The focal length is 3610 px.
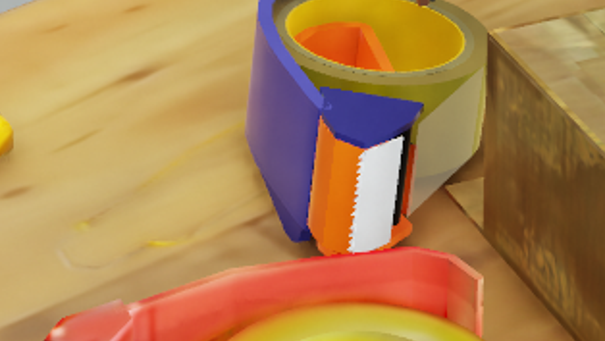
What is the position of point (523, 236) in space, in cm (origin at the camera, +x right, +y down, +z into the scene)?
(8.8, 2.6, 144.7)

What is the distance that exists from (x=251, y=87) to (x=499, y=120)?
13.6 cm

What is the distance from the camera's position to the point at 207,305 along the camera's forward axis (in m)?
1.359

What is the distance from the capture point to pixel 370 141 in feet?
4.687

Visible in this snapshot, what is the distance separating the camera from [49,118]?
5.169 ft

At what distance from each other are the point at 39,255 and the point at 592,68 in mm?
244

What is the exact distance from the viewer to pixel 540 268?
1437 millimetres

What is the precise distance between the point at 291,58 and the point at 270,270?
0.495 feet

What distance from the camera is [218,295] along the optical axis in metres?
1.360

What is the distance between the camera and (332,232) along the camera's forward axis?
4.761 feet

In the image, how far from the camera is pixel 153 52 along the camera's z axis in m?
1.624

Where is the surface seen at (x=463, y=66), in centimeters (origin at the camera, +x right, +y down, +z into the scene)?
(6.8, -4.4, 151.6)

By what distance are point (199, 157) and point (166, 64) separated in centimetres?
8.2

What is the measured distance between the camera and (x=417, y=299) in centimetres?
138.2

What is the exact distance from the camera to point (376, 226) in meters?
1.452

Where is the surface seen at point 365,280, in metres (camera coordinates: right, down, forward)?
(0.024, 0.042, 1.375)

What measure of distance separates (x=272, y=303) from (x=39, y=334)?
0.112 meters
